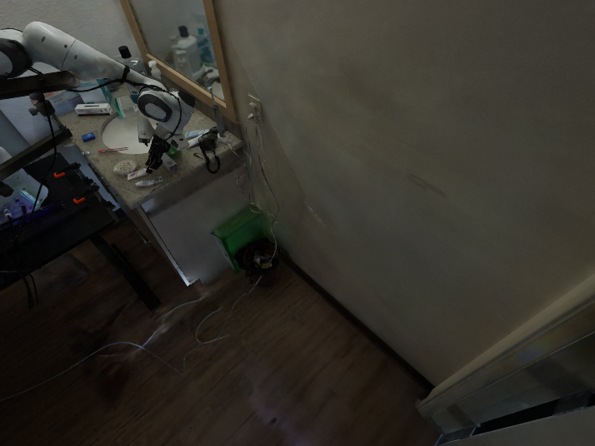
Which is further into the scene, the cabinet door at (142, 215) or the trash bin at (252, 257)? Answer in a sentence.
The more distant is the trash bin.
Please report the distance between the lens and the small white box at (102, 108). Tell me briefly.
Maybe 1.61m.
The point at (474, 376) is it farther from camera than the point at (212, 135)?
nope
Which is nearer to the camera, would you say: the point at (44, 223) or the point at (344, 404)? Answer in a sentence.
The point at (44, 223) is closer.
